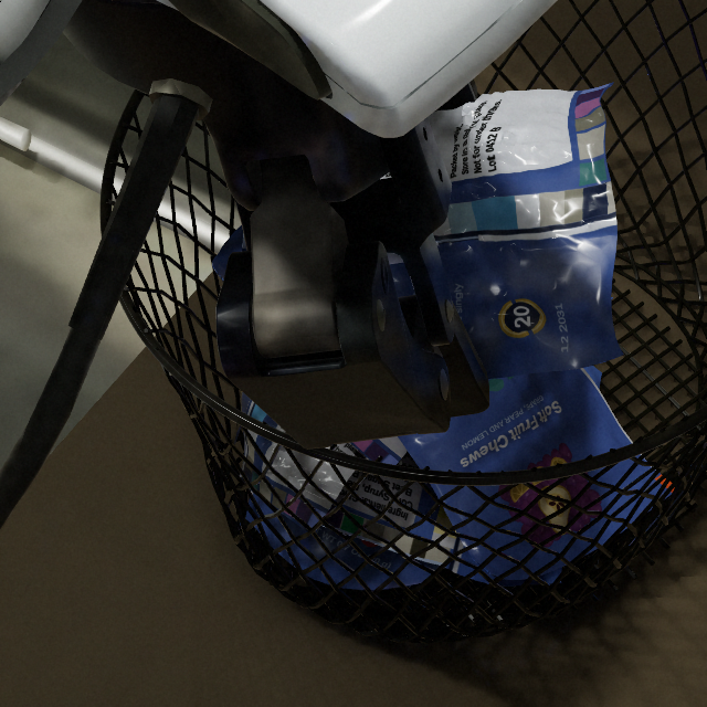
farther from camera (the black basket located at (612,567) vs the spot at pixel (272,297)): the black basket located at (612,567)
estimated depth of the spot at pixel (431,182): 447 millimetres
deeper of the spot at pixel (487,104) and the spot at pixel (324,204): the spot at pixel (487,104)
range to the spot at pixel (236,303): 416 millimetres
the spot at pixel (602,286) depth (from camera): 513 millimetres
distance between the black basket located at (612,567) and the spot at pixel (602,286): 157 millimetres
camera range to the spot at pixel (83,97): 1039 millimetres
